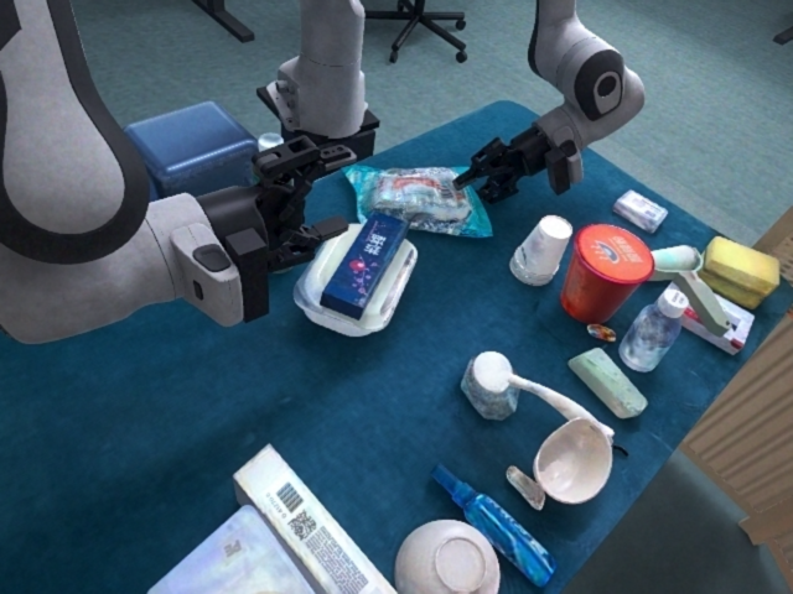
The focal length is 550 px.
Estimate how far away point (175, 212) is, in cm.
47.2
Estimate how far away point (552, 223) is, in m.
0.854
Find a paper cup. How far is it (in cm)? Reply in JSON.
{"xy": [554, 234], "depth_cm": 83.8}
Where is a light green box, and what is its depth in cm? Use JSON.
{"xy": [606, 375], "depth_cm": 77.0}
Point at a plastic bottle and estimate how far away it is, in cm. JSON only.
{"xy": [638, 344], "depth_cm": 78.8}
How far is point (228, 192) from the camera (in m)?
0.509
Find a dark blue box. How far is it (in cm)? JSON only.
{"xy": [389, 230], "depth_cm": 78.8}
